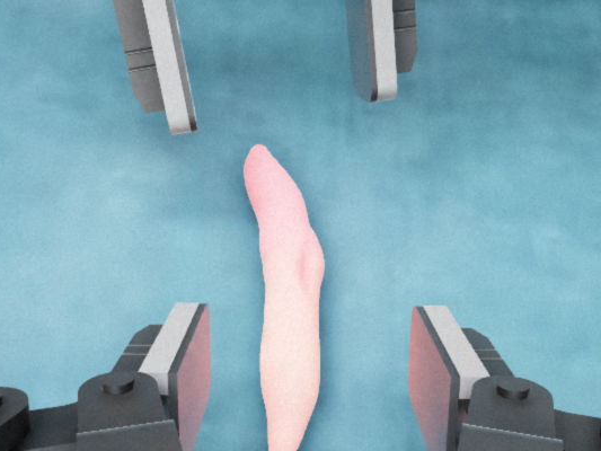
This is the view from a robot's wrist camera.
Question: Depth reading at the point at 500,7?
Answer: Somewhere near 0.264 meters.

Question: Find the distance between the point at 204,77 and the camera.
Answer: 0.245 meters, roughly.

Question: How long would a straight line from the point at 246,360 to the point at 204,77 be?
Answer: Around 0.104 meters, point to point.

Question: Need depth of the point at 289,272 from the camera.
Answer: That's 0.192 meters.

Question: I'm trying to tell which is farther from the camera, the point at 246,360 or the point at 50,10.
Answer: The farther one is the point at 50,10.

Question: The point at 414,441 closer than 0.36 meters to the lens? Yes or no?
Answer: Yes

Question: Estimate the real-world distance between the point at 414,441 and the point at 86,326.
Answer: It's about 0.098 meters.

